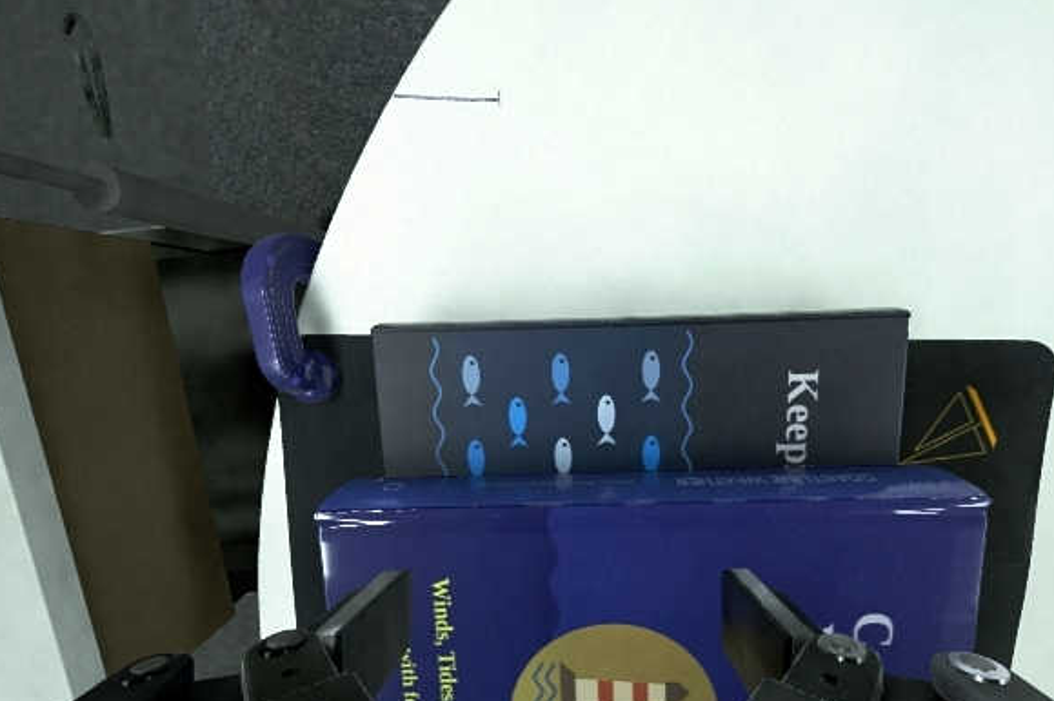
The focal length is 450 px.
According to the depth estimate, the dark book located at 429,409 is 20.6cm from the camera.
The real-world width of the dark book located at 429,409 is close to 7.1cm.
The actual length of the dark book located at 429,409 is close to 23.5cm.
